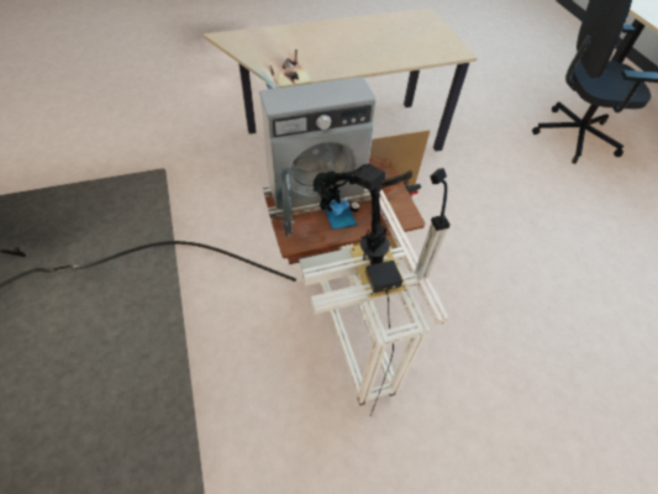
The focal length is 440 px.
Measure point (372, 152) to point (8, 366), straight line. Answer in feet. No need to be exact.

About 6 feet apart.

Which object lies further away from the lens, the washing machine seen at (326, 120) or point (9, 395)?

That would be point (9, 395).

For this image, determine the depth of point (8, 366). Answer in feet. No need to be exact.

The camera is 7 feet from point (8, 366).

